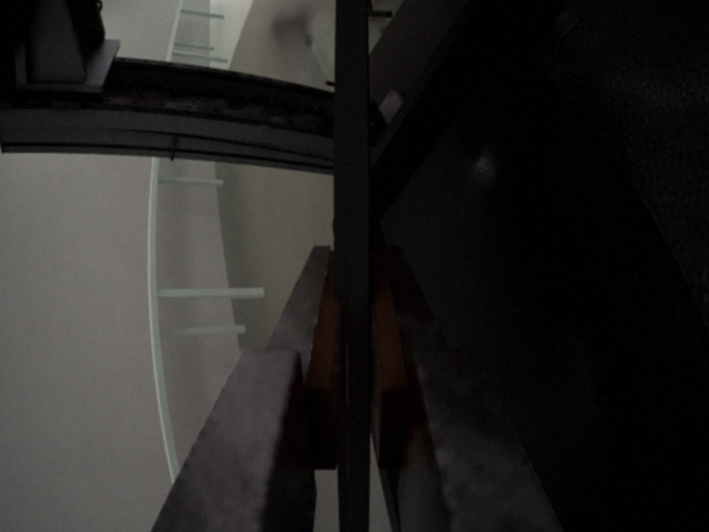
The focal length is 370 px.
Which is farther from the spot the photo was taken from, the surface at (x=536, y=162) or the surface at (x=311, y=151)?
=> surface at (x=311, y=151)
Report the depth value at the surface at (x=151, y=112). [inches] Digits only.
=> 17.3
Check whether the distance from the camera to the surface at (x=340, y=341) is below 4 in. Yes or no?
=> Yes
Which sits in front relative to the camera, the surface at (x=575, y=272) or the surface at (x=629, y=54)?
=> surface at (x=629, y=54)
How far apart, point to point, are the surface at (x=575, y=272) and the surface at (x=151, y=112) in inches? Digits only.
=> 20.7
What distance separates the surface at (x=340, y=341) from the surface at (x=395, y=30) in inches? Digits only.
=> 33.7
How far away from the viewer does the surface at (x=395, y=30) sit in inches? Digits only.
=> 28.3
